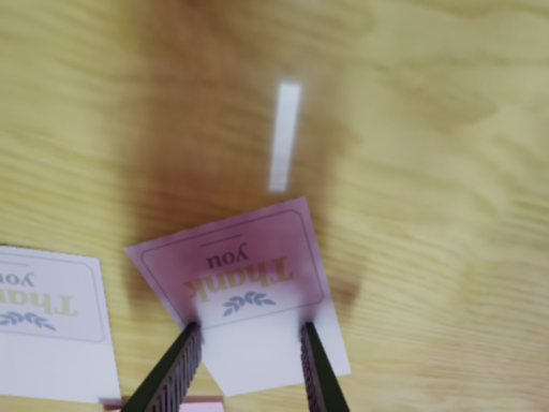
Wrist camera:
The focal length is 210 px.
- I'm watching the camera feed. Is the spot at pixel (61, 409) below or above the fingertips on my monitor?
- below
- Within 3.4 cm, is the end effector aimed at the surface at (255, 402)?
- no
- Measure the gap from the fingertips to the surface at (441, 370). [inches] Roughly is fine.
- 5 in
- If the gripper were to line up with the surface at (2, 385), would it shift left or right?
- left
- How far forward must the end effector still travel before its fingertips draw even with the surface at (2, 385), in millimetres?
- 18 mm
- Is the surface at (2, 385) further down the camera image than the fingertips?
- yes
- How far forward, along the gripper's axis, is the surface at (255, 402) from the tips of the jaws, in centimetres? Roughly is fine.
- 3 cm
